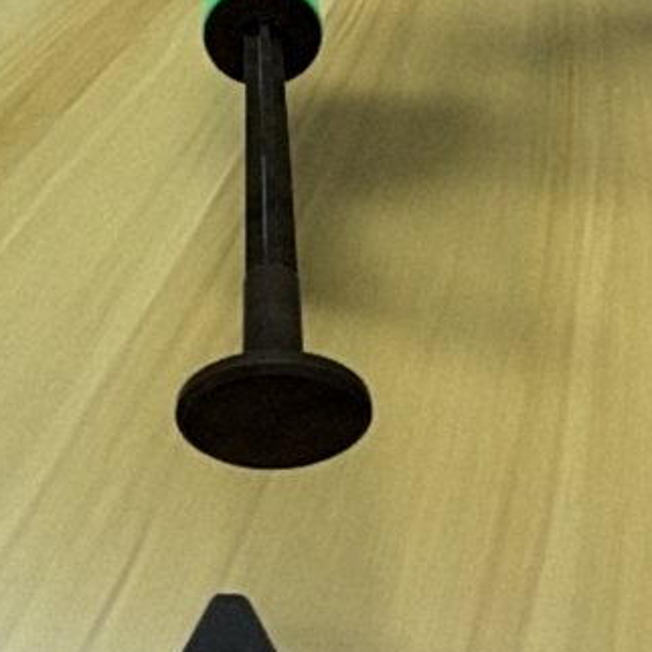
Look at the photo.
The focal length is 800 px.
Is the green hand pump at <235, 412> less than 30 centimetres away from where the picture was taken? yes
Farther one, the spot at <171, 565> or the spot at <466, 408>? spot at <466, 408>
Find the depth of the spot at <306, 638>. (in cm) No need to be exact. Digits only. 19
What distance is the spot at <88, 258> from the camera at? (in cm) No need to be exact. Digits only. 27
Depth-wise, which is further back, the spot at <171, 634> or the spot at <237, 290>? spot at <237, 290>
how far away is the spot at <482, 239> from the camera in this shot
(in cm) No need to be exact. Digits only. 29
